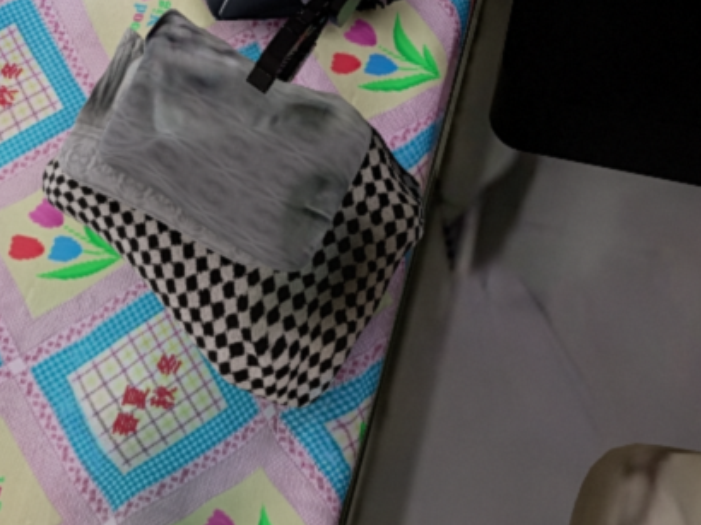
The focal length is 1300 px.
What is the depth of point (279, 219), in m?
1.506
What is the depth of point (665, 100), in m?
2.156
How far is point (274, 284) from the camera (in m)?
1.537
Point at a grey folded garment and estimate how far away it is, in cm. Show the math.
Pixel: (238, 187)
Endpoints: (97, 80), (340, 206)
Size in pixels = √((340 - 97)² + (206 - 80)²) = 274 px
Real size ≈ 31.9 cm
Distance = focal length × real size / size in pixels = 1300 × 31.9 / 274 = 151.4 cm
